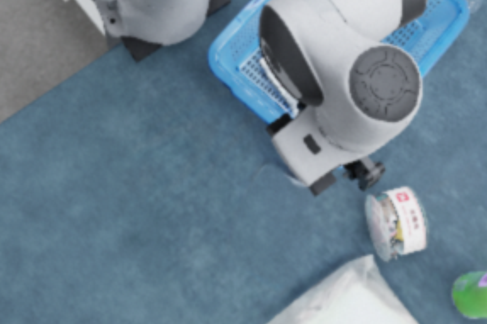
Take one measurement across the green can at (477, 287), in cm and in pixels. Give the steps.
Physical size ≈ 6.3 cm
Endpoints: (476, 271), (479, 316)
Size in pixels = √((479 − 476)² + (316 − 271)²) = 45 px
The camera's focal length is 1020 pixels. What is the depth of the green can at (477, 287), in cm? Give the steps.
Distance from the camera = focal length × physical size ÷ size in pixels = 1020 × 6.3 ÷ 45 = 142.8 cm
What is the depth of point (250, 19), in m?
1.48
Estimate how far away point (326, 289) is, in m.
1.49
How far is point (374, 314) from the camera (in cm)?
146.9
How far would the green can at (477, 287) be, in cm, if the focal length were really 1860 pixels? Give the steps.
Distance from the camera = focal length × physical size ÷ size in pixels = 1860 × 6.3 ÷ 45 = 260.4 cm
